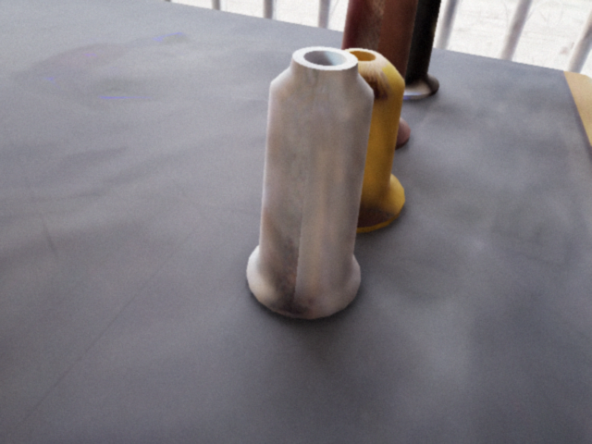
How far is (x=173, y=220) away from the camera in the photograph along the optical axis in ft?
0.88

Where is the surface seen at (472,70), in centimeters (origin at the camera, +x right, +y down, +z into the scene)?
(19.4, -16.6, 49.3)

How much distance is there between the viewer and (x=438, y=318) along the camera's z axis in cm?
22.1

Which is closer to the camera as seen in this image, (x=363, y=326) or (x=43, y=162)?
(x=363, y=326)

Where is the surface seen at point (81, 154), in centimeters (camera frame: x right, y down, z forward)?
(-15.2, -4.8, 31.7)

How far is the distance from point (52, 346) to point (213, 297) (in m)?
0.07

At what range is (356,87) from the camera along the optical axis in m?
0.16

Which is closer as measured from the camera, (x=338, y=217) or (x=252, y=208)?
(x=338, y=217)

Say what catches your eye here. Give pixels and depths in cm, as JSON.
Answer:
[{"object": "thread spool", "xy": [314, 117], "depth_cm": 15.7}]

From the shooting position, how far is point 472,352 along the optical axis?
0.679 ft

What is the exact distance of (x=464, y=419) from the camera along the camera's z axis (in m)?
0.18

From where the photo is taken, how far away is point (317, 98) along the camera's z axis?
0.16 m

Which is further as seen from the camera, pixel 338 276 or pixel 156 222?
pixel 156 222

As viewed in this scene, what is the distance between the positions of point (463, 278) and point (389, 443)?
105 mm

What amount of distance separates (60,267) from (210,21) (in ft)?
1.45

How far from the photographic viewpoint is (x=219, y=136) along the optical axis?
0.35 m

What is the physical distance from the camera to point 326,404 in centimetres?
18.3

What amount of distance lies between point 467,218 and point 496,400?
126 millimetres
